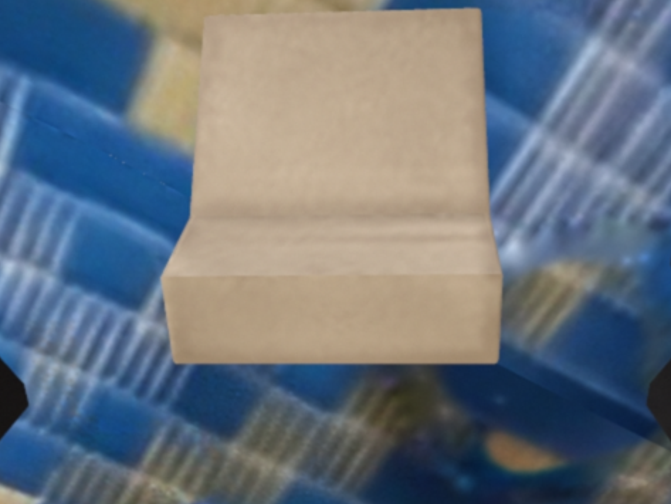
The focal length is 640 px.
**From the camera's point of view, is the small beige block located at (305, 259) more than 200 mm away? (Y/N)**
N

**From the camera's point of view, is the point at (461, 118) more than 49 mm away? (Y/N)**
Y

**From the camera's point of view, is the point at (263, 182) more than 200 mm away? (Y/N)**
N

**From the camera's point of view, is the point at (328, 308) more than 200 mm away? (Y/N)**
N

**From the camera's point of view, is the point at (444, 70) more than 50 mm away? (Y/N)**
Y

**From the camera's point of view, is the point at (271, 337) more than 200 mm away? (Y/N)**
N

